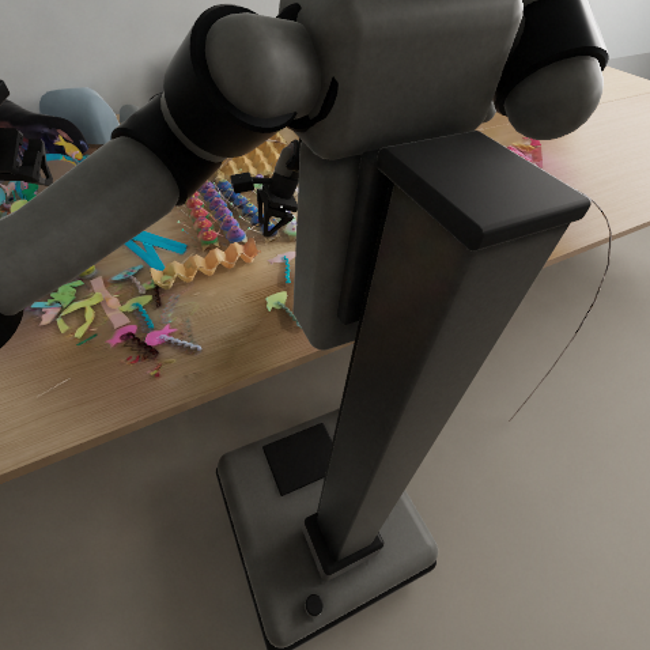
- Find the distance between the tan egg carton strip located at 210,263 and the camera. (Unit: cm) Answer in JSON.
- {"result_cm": 91}
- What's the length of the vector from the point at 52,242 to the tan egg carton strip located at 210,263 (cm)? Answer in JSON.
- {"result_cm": 63}
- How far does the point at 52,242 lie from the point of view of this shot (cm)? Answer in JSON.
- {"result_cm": 30}
